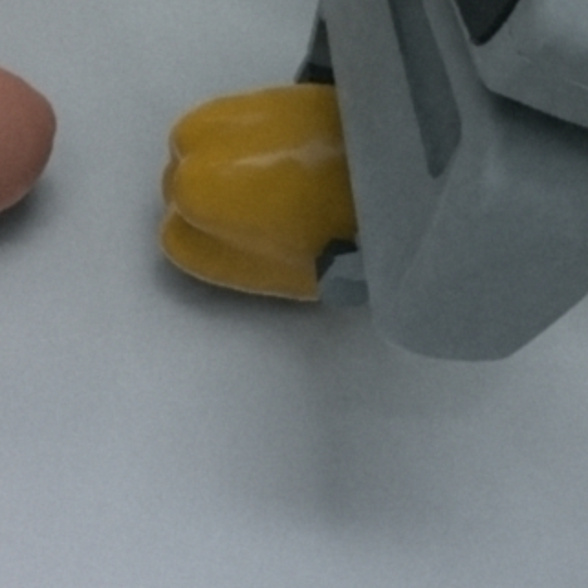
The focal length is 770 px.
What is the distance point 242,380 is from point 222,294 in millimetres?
36

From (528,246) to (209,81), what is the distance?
0.23 metres

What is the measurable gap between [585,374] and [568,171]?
0.21m

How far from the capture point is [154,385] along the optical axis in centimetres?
26.4

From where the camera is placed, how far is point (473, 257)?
0.16 meters

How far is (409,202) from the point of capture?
0.614ft

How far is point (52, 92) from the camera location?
315 mm

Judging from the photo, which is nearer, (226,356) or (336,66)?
(336,66)

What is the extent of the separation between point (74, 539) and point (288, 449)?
0.07 meters

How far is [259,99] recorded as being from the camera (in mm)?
262

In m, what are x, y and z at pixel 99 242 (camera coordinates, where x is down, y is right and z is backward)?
(-0.020, -0.070, -0.285)

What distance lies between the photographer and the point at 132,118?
0.32 metres

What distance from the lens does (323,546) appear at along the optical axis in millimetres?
255

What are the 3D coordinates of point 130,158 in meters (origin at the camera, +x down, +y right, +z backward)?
(-0.055, -0.065, -0.312)

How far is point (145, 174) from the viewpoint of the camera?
12.22 inches

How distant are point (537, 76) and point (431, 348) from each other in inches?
3.08

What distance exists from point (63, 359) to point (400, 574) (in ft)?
0.43

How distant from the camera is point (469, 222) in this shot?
6.08 inches

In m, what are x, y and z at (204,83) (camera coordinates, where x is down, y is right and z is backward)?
(-0.098, -0.042, -0.353)
